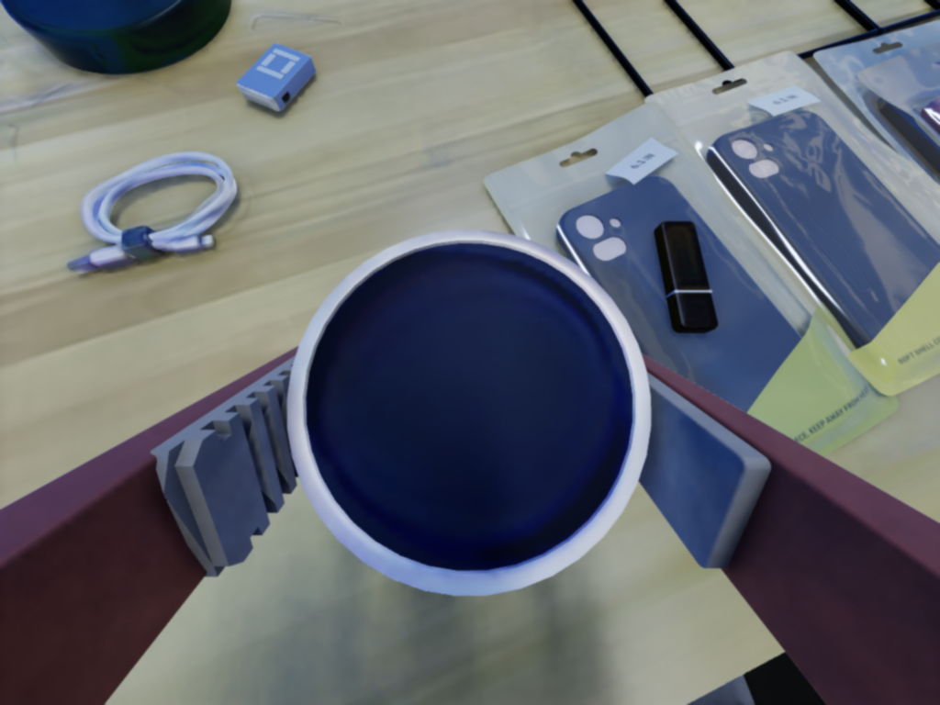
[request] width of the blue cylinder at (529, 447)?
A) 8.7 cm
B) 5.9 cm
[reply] B
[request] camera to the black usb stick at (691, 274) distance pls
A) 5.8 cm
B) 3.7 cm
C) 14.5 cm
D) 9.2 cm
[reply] C
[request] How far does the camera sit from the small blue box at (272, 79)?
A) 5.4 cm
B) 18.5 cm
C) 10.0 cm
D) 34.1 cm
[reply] B
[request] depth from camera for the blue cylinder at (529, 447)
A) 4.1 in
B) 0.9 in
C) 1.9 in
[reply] C
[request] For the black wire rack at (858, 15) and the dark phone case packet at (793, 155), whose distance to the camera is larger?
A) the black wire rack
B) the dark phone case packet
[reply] A
